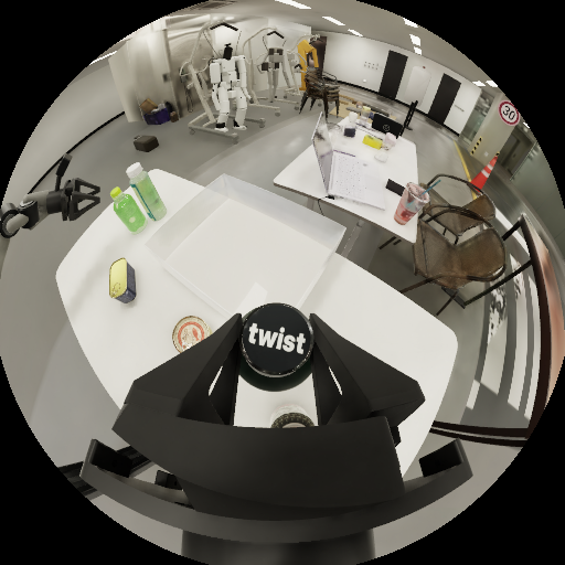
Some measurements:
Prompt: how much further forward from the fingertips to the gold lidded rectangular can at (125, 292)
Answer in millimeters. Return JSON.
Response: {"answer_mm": 203}

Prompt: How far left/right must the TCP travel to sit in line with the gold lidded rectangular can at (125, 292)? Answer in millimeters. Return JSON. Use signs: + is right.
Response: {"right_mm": -333}

